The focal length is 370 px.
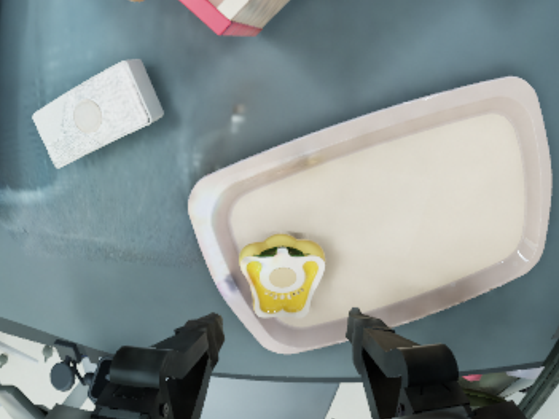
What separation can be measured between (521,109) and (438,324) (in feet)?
0.567

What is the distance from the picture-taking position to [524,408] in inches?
12.52

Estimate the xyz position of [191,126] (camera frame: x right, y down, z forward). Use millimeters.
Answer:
(-50, -47, 200)

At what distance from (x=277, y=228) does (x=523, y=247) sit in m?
0.180

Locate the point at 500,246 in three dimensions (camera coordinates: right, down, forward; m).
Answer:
(0.158, 0.027, 0.228)

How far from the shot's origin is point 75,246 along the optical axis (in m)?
0.236

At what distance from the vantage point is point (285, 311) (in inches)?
8.92

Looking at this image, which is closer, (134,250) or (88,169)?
(88,169)

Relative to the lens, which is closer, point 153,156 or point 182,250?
point 153,156

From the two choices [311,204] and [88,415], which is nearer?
[88,415]

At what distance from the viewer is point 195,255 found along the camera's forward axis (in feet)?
0.773

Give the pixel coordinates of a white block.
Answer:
(117, 110)

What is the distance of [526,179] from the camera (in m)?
0.206

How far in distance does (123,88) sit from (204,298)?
151mm

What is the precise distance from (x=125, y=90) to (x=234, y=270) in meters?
0.126

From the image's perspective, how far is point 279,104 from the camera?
19.4 cm

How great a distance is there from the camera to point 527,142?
7.52 inches

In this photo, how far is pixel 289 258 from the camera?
0.201 m
